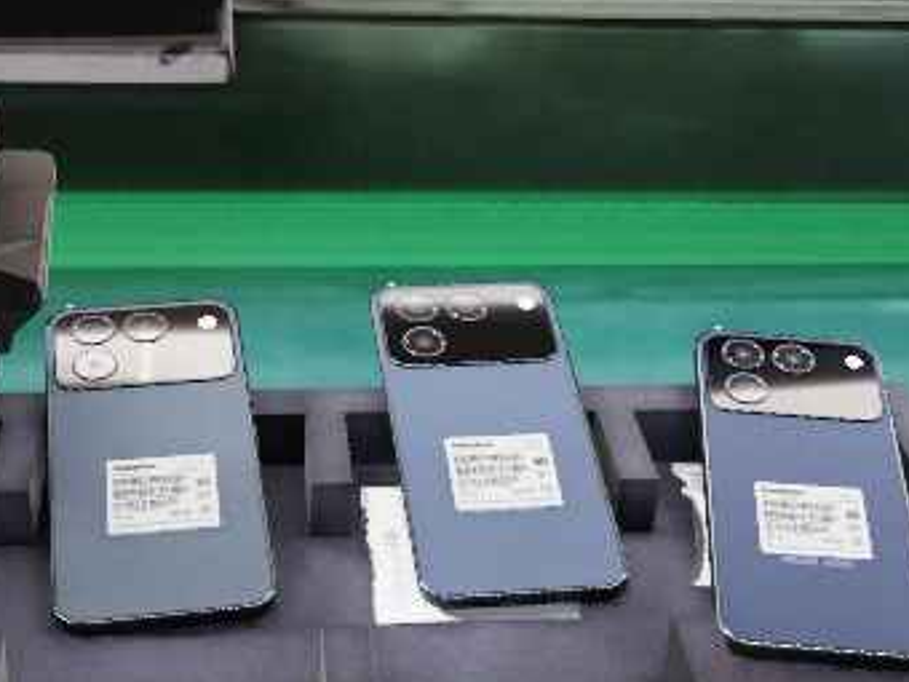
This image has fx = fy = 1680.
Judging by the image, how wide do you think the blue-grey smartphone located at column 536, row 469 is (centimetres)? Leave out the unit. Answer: 7.8
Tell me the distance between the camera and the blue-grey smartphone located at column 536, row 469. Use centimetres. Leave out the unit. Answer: 63.3
